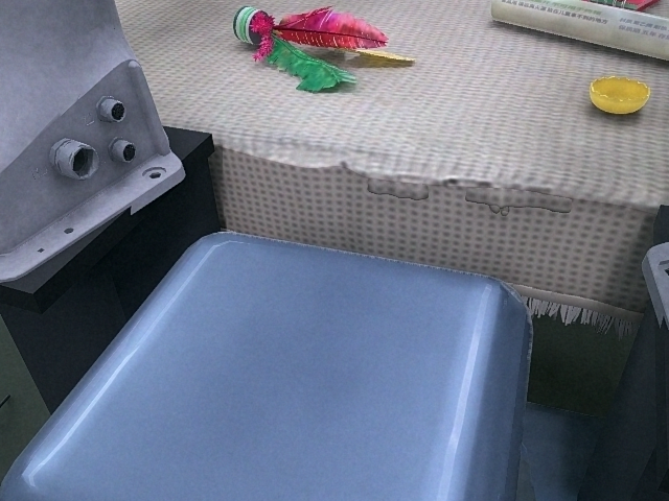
- depth at the colourful feather shuttlecock seen at (248, 31) (cm): 67.0
- range to the spot at pixel (129, 351) (cm): 29.9
- the spot at pixel (567, 256)/the spot at pixel (76, 17) closer to camera: spot at pixel (76, 17)
- Euclidean the colourful feather shuttlecock seen at (248, 31)–the spot at pixel (567, 256) (cm): 40.5
- Euclidean distance the spot at pixel (76, 17) to the spot at pixel (520, 136) (cm): 33.7
- depth of the spot at pixel (104, 320) (cm): 48.4
